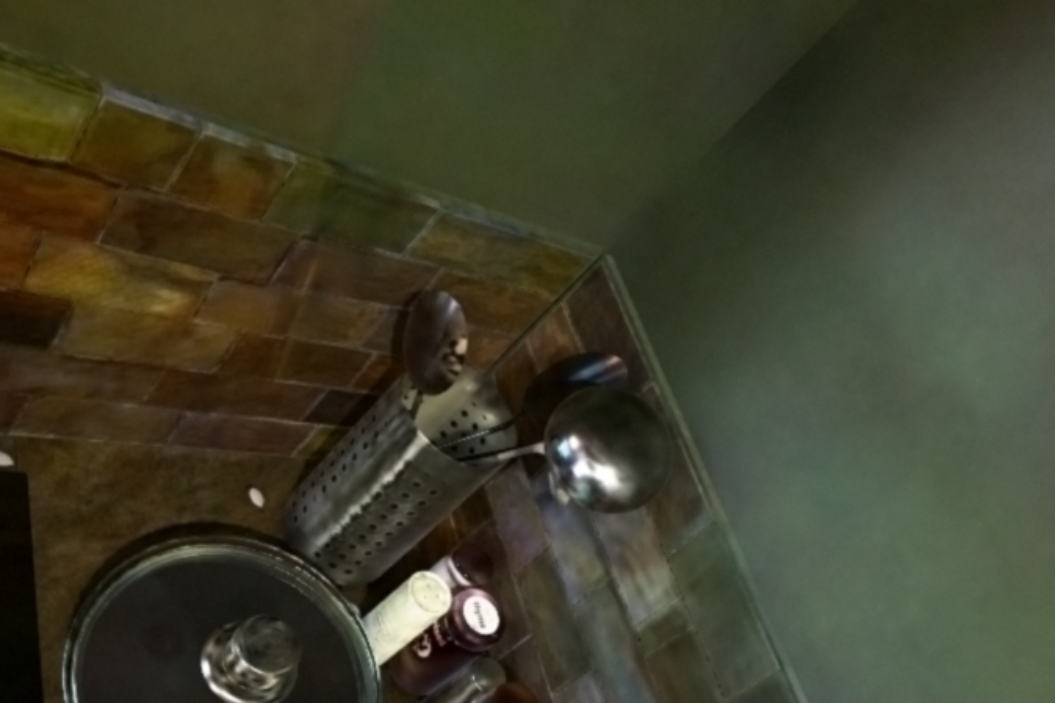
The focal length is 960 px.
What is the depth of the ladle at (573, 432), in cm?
63.4
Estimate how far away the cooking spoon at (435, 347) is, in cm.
68.0
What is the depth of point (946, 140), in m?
0.560
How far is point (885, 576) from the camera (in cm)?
55.6
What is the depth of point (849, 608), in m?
0.569
